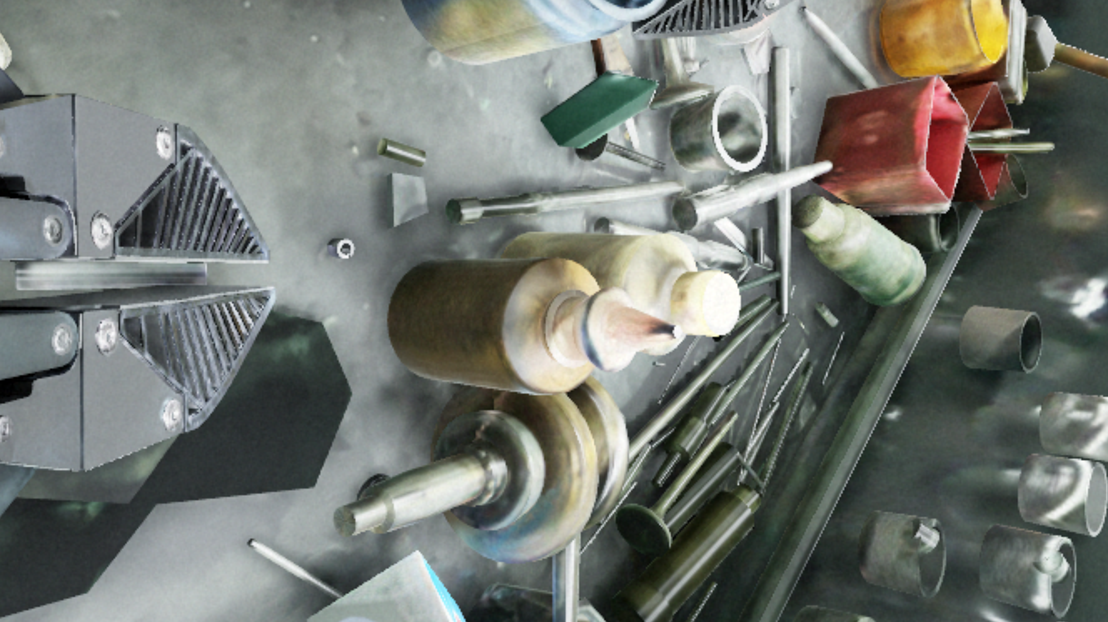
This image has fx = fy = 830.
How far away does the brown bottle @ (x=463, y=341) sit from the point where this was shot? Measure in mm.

333 millimetres

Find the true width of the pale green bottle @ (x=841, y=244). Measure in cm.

4.8 centimetres

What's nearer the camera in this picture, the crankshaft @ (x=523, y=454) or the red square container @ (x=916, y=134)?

the crankshaft

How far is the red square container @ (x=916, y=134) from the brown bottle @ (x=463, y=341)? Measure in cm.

40.7 centimetres

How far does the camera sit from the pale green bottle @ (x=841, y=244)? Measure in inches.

24.0 inches

